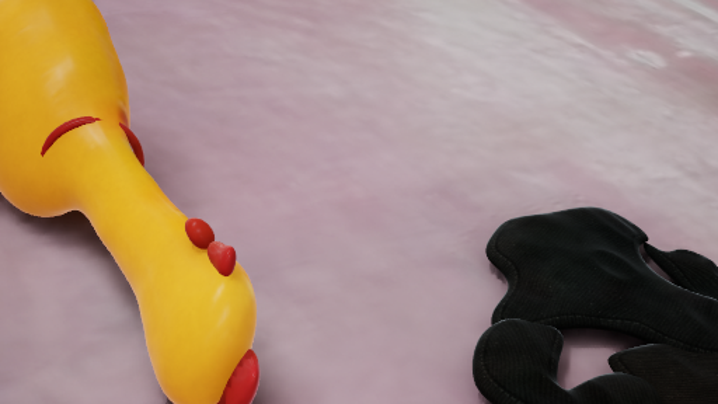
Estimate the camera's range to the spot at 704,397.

492 millimeters

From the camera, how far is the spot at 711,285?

577 millimeters

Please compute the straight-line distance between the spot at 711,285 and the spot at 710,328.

45 millimeters

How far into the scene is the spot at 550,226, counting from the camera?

592 millimeters

